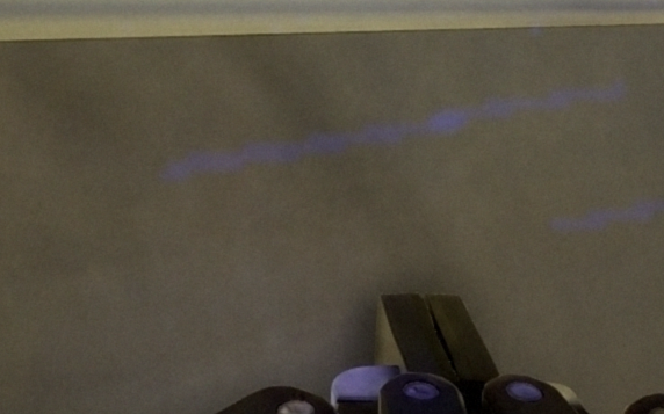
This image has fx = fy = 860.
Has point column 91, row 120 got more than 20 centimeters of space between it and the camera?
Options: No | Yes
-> No
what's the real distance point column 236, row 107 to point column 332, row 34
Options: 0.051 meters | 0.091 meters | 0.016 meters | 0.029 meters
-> 0.029 meters
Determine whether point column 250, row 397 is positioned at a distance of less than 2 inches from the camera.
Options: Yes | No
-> No
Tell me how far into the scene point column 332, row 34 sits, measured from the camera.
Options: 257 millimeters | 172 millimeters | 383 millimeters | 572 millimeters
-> 172 millimeters
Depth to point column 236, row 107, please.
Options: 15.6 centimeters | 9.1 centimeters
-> 15.6 centimeters
